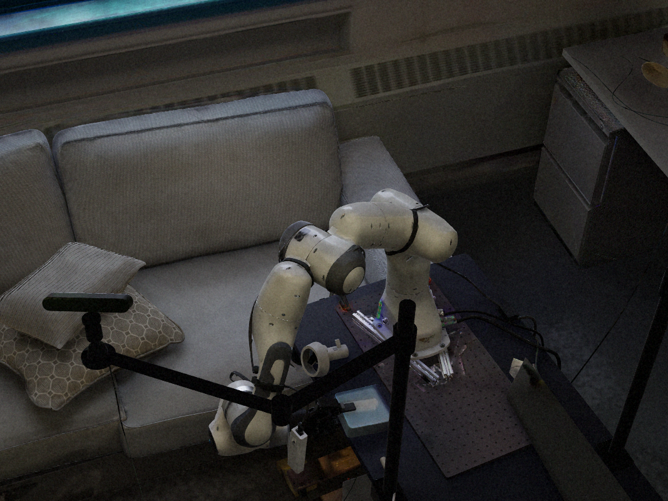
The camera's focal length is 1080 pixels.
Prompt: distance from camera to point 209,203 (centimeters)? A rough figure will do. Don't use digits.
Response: Three hundred fifty-four centimetres.

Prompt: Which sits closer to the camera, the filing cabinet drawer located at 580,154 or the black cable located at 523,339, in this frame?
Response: The black cable.

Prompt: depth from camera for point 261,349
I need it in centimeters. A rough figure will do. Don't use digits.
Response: Two hundred thirty-eight centimetres.

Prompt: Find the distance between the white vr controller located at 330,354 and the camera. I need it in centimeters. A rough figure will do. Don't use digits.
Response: Two hundred eighty-two centimetres.

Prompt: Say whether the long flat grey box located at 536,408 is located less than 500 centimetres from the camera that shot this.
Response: Yes.

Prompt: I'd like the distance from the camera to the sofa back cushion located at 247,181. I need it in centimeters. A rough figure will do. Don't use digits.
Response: Three hundred fifty-five centimetres.

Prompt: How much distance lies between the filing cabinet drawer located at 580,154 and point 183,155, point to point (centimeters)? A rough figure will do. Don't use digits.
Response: One hundred forty-four centimetres.

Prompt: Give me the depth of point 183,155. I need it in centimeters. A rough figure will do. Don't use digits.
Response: Three hundred forty-seven centimetres.

